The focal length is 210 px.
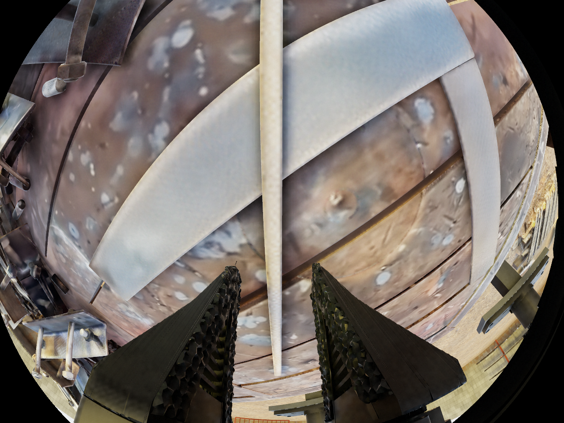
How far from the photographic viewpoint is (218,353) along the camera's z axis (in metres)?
0.065

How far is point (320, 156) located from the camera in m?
0.082

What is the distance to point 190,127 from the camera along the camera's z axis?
2.76 inches

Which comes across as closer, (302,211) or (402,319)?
(302,211)

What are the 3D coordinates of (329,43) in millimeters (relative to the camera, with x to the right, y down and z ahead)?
(18, -62, 57)

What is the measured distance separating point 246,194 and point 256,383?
0.277 meters

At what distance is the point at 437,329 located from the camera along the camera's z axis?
0.169 meters

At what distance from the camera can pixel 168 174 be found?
7.8 cm

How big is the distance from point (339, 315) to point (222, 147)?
7.2 cm

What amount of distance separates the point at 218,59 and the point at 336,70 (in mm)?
45

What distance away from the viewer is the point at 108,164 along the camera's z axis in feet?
0.254

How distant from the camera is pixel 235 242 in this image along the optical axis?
100mm

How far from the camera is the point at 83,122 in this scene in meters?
0.065

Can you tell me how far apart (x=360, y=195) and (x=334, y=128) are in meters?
0.034

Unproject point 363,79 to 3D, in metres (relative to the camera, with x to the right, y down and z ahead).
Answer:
(0.031, -0.051, 0.064)

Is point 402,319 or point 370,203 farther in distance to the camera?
point 402,319

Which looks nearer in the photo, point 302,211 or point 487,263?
point 302,211
